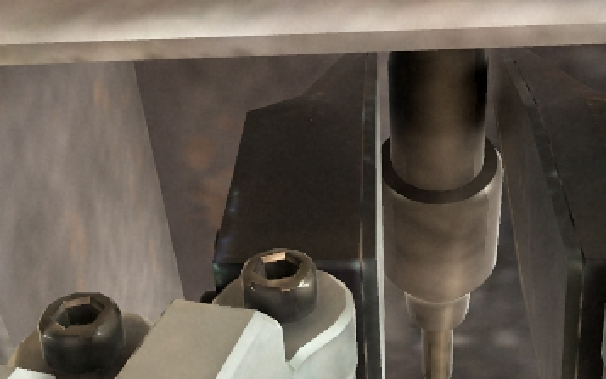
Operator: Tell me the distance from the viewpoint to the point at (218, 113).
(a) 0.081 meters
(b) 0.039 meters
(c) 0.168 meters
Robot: c
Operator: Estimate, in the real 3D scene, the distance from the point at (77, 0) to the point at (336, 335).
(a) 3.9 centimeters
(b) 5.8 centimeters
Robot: a
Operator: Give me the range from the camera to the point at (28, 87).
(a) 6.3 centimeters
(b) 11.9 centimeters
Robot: b
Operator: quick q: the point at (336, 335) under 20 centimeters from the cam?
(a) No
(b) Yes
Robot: b
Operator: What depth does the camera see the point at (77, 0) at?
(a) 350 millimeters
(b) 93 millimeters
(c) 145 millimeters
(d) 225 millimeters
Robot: b
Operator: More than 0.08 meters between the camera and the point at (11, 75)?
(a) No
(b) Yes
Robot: b
